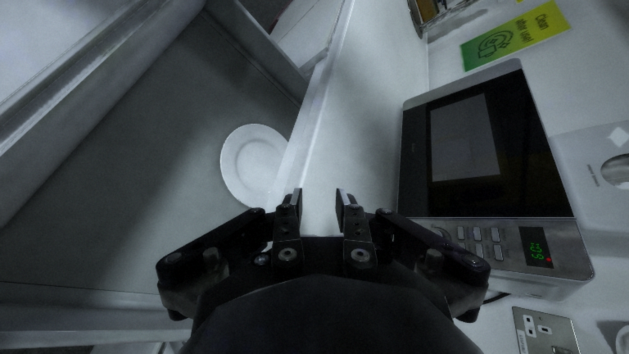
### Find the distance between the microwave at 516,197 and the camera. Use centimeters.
30.9 centimeters

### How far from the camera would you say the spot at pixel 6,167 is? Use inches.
5.8 inches

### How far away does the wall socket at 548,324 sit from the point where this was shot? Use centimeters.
41.4 centimeters

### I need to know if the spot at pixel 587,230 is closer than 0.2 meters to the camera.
No

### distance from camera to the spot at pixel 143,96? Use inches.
12.0 inches

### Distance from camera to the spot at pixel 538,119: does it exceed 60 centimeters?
No

